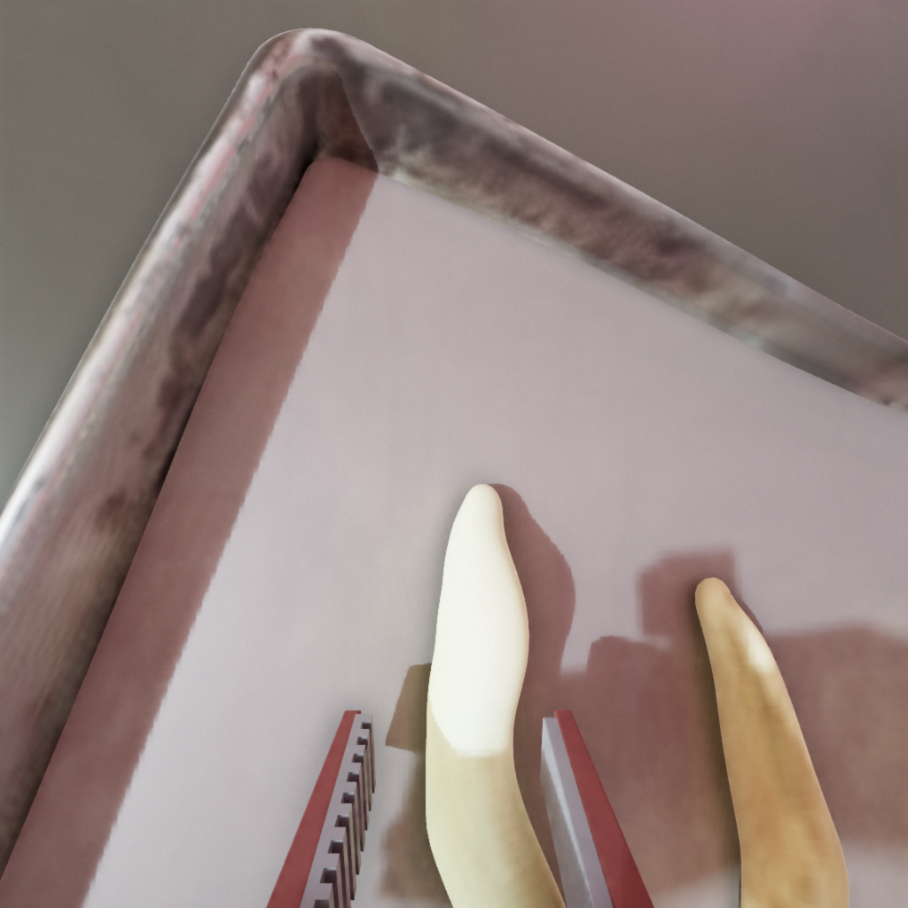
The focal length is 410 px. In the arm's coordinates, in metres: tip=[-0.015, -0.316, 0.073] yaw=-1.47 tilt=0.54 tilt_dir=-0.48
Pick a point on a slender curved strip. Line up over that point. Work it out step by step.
Slender curved strip: at (755, 703)
Where the gripper would land: (438, 721)
Error right in the picture: about 0.105 m
Error up in the picture: about -0.003 m
Picture right, in the arm's axes = (cos(yaw), sin(yaw)) = (cos(-1.47), sin(-1.47)) = (0.101, -0.995)
Picture up, in the arm's axes = (-sin(yaw), cos(yaw)) = (0.995, 0.101)
Move = error right * picture right + error up * picture up = 0.105 * (0.101, -0.995) + (-0.003) * (0.995, 0.101) = (0.008, -0.105) m
Goal = tip + move = (-0.015, -0.316) + (0.008, -0.105) = (-0.007, -0.421) m
Distance to move = sqrt(0.008^2 + (-0.105)^2) = 0.105 m
Lined up already (within 0.02 m)? 0.105 >= 0.02, so no
